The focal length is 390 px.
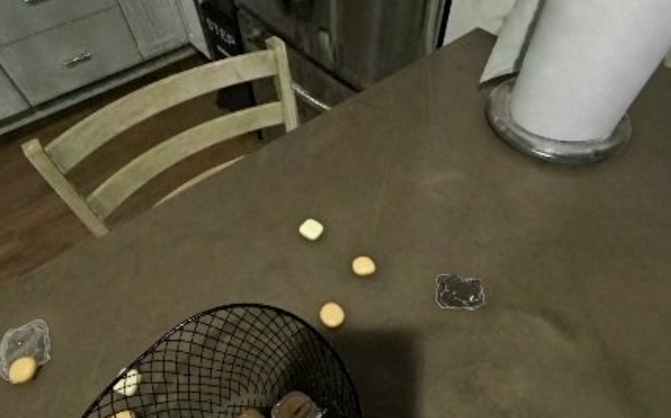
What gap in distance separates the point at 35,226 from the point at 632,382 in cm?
201.1

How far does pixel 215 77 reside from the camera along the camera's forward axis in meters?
0.685

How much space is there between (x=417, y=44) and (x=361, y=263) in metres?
0.562

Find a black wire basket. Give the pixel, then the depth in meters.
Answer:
(275,309), 0.285 meters

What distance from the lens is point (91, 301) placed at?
1.351ft

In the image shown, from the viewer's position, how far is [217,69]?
0.679m

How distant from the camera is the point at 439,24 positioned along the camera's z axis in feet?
2.631

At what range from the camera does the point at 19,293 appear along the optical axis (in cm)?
41.9

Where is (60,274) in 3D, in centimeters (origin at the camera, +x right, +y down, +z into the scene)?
(-31.6, 7.6, 43.3)

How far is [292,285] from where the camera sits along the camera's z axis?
1.379ft

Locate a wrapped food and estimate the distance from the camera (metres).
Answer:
(295,404), 0.315 metres

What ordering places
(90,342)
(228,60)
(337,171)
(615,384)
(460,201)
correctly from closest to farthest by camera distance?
(615,384)
(90,342)
(460,201)
(337,171)
(228,60)

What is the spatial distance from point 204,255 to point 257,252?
2.44 inches

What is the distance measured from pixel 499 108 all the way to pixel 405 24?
0.334m

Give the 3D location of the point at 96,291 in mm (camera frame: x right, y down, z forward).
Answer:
(-265, 92, 419)

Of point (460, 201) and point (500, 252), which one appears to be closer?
point (500, 252)

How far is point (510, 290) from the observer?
0.413 m

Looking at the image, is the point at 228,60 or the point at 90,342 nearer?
the point at 90,342

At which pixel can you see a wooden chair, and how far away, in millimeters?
(76, 141), 577 millimeters

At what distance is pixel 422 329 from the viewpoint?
1.273ft
